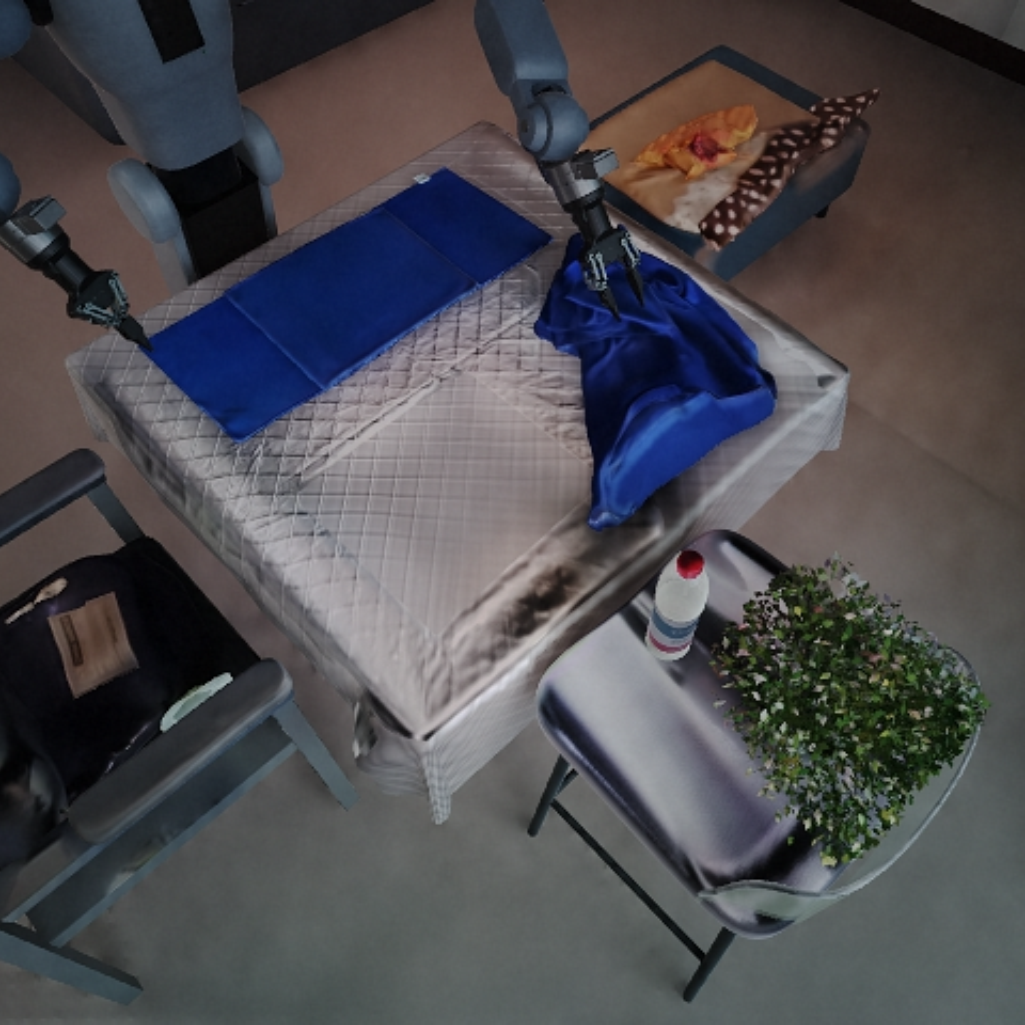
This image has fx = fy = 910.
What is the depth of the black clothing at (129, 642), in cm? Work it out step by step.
Real size: about 29.4 cm
Endpoints: (28, 708), (191, 602)
Size in the image = sqrt((191 - 28)^2 + (708 - 602)^2) = 194 px
Depth = focal length * real size / size in the image = 910 * 29.4 / 194 = 137.9 cm
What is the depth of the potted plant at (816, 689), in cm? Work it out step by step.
Real size: about 26.1 cm
Endpoints: (743, 620), (922, 789)
Size in the image = sqrt((922 - 743)^2 + (789 - 620)^2) = 246 px
Depth = focal length * real size / size in the image = 910 * 26.1 / 246 = 96.5 cm
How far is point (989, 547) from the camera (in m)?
2.198
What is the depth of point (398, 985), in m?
1.661
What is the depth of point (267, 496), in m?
1.372
